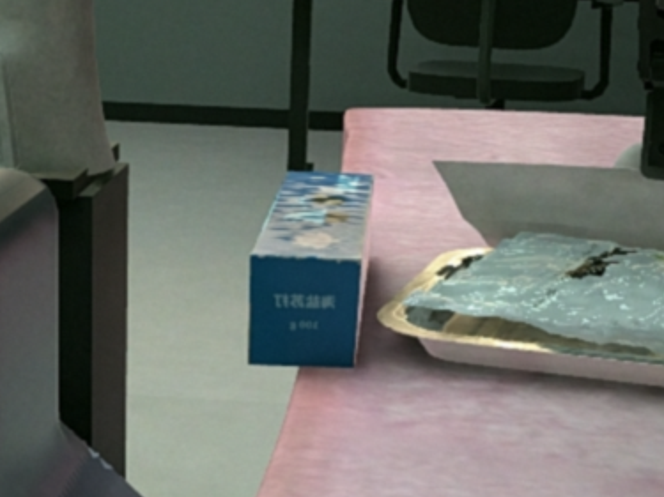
| nearest to cam (the white snack bag located at (657,313)|point (30,352)) | The white snack bag located at (657,313). |
| the blue cracker box located at (291,264) depth (from camera) | 66.5 centimetres. |
| depth reading for point (576,321) | 69.2 centimetres. |
| point (544,414) distance from lens | 62.6 centimetres. |
| point (498,184) distance from the white snack bag located at (657,313) | 10.6 centimetres. |
| depth at point (55,179) | 103.5 centimetres. |
